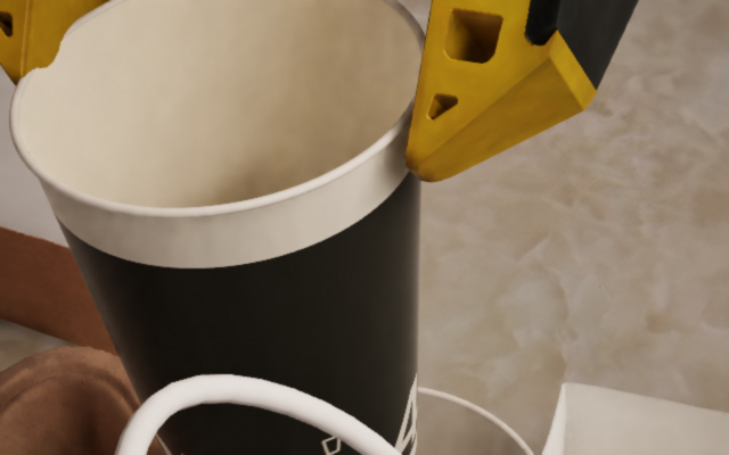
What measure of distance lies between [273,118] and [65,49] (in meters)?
0.056

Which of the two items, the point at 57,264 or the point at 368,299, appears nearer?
the point at 368,299

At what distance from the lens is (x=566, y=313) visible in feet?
2.584

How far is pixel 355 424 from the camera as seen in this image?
0.312m

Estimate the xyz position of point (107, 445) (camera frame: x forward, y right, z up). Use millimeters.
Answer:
(613, -85, -72)

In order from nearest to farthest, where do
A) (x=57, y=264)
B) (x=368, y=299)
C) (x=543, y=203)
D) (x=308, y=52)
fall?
(x=368, y=299)
(x=308, y=52)
(x=57, y=264)
(x=543, y=203)

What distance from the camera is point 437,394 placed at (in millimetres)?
491

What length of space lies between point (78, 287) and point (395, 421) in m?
0.355

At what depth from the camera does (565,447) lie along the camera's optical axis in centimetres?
40.0

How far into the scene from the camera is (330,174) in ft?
1.152

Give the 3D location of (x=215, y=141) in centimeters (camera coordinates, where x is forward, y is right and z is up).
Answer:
(43.6, -3.5, 2.0)

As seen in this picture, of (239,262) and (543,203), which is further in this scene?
(543,203)

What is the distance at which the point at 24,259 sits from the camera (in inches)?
29.69

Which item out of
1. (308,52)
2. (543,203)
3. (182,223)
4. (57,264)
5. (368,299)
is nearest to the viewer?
(182,223)

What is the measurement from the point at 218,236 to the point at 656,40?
61.4 cm

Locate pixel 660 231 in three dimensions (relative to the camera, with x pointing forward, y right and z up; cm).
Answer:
(82.6, 13.2, -0.2)

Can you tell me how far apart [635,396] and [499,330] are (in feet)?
1.294

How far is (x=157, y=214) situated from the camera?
1.144ft

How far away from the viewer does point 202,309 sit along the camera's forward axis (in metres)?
0.370

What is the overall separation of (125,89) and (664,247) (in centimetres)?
44.3

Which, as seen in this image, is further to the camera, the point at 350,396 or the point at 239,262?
the point at 350,396

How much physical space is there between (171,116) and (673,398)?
14.78 inches

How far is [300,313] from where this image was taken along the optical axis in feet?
1.226
